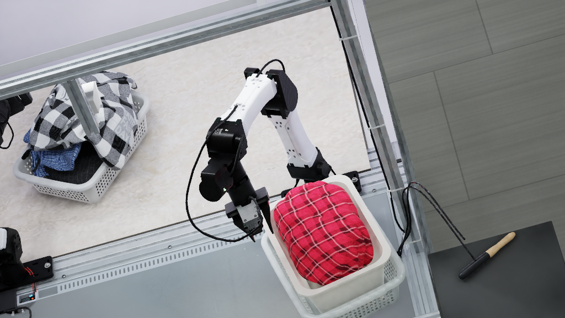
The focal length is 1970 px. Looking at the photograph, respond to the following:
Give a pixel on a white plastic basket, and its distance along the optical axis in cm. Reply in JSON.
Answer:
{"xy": [60, 187], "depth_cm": 501.6}

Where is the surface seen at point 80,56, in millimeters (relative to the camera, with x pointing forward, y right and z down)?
(5520, -566, -288)

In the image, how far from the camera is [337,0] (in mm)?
4146

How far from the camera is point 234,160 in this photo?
439.7cm

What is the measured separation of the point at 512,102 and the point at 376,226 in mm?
1650

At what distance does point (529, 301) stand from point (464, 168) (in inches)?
57.52

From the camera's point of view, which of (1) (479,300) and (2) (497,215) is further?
(2) (497,215)

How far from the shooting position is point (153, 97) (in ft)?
17.49

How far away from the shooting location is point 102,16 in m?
5.44

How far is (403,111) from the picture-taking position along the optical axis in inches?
242.67

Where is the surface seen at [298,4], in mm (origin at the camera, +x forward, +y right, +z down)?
(4130, 34, -323)

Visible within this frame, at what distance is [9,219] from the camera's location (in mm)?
5137

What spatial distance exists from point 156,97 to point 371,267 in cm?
111.8

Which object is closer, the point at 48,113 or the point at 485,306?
the point at 485,306

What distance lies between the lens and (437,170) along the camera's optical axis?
5.94 meters

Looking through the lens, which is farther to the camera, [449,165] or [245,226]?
[449,165]

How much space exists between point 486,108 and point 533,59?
0.24 meters

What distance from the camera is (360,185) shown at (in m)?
4.86
